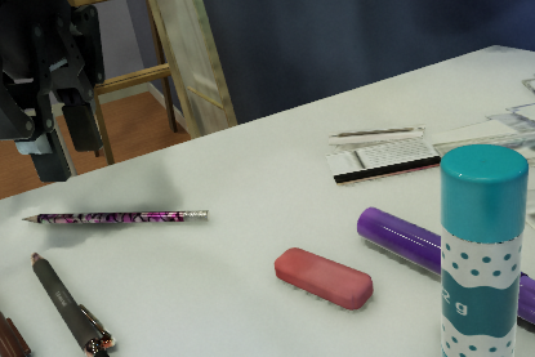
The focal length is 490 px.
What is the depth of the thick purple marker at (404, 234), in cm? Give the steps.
True size: about 2.0 cm
Opposite edges: (395, 254), (410, 223)
Apparent size = sqrt((410 - 395)^2 + (254 - 223)^2) = 34 px
Depth = focal length * true size / apparent size = 490 * 2.0 / 34 = 28.8 cm
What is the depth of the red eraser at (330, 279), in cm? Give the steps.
True size: about 5.6 cm
Opposite edges: (278, 257), (369, 296)
Apparent size = sqrt((369 - 278)^2 + (296 - 257)^2) = 99 px
Depth = focal length * true size / apparent size = 490 * 5.6 / 99 = 27.7 cm
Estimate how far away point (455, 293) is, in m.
0.180
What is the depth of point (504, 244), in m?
0.163
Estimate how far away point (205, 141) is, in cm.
49.5
